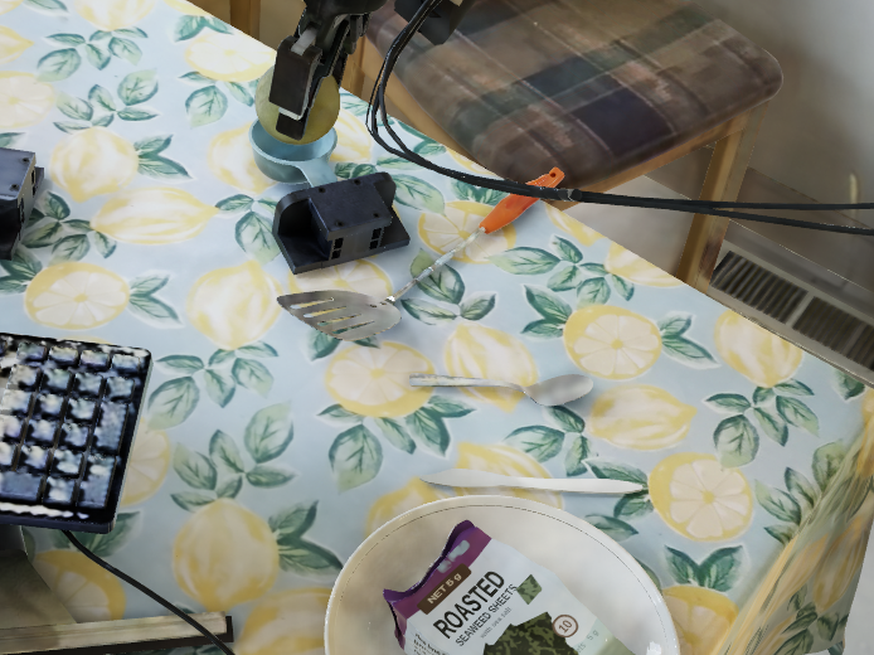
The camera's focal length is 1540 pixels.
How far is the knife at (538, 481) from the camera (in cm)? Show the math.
Physical size ≈ 15.3 cm
Edges: (421, 476), (642, 487)
Apparent size = √((642 − 421)² + (487 − 476)²) = 221 px
Distance from the camera = focal length × physical size ÷ apparent size = 1540 × 15.3 ÷ 221 = 106.6 cm
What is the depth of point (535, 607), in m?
0.931
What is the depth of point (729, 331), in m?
1.197
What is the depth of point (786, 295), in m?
2.368
